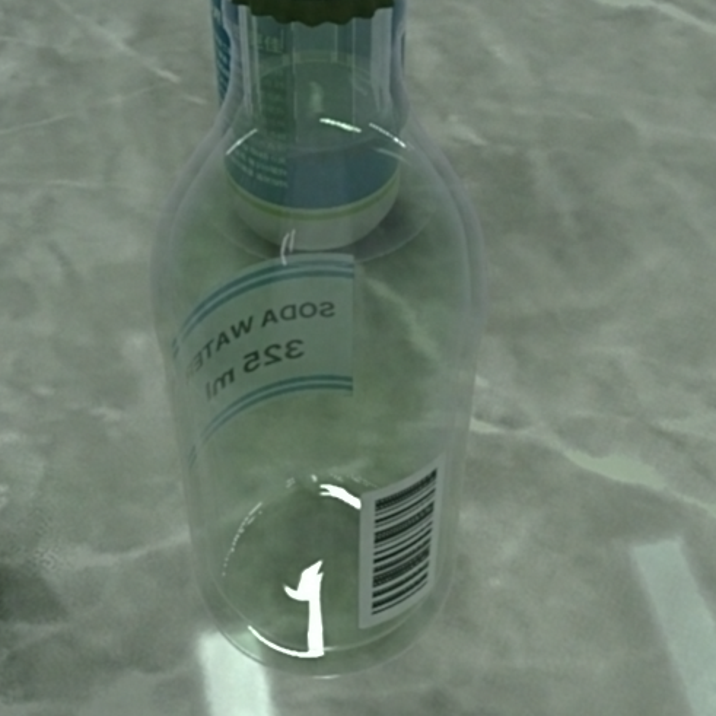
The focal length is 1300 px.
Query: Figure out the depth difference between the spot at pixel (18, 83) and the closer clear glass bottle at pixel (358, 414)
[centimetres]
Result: 22.3
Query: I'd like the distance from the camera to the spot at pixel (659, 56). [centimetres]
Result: 46.1
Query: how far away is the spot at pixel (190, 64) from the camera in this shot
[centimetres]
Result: 45.3
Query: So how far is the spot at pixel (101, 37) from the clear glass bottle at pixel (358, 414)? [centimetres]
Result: 28.7
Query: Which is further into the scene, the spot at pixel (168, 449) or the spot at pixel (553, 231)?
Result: spot at pixel (553, 231)
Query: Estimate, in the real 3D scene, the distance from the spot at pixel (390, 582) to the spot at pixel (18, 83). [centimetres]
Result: 25.7
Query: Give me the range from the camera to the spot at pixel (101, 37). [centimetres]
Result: 46.4
